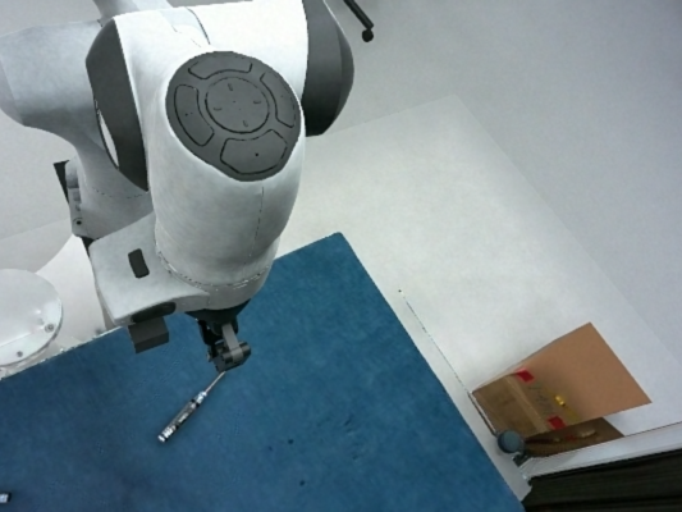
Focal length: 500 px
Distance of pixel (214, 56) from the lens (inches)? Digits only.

10.3

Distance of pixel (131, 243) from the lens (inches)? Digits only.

14.0

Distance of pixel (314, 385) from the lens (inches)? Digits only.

33.3

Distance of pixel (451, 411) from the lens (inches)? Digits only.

35.2

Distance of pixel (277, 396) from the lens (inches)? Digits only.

32.3

